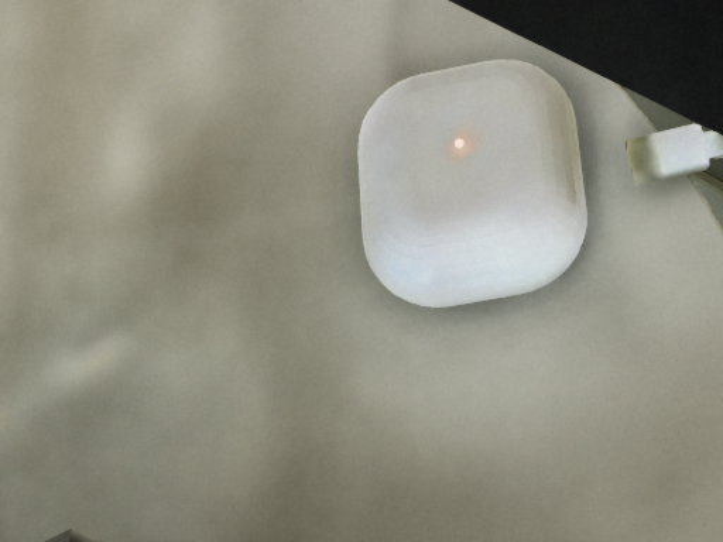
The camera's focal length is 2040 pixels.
lens-to-charging cable @ (657, 164) distance - 423 millimeters.
sensor-to-point (716, 144) distance - 422 millimeters.
viewer distance to the white earbud case @ (496, 218) - 409 millimeters.
